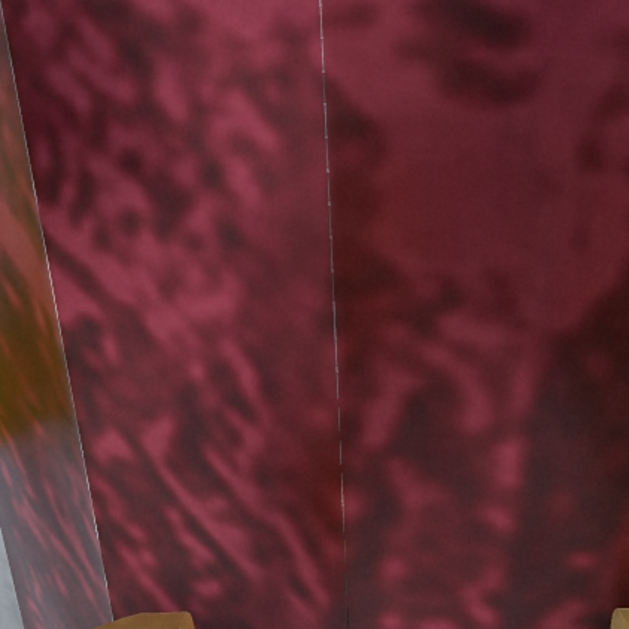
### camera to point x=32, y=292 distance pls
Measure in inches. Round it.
4 in

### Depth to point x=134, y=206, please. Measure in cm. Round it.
9 cm

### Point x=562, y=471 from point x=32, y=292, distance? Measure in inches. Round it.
2 in

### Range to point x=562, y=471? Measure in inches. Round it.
3 in

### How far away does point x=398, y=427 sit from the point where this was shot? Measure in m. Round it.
0.09 m

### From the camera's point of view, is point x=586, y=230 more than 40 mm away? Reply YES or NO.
YES

